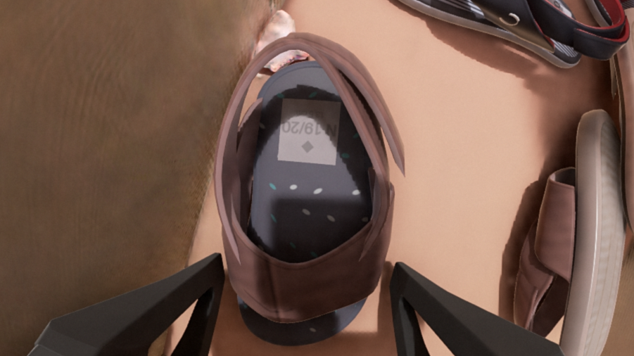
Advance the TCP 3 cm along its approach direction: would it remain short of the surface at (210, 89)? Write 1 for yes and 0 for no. 0
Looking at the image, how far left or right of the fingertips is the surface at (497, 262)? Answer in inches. Right: 4.0 in.
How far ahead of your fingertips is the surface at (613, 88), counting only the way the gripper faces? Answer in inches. Approximately 1.0 in.
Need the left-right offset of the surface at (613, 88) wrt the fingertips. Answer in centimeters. Right: 18.1 cm.
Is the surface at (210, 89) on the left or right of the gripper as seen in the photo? Left.
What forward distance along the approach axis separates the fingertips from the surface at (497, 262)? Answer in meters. Approximately 0.012 m.
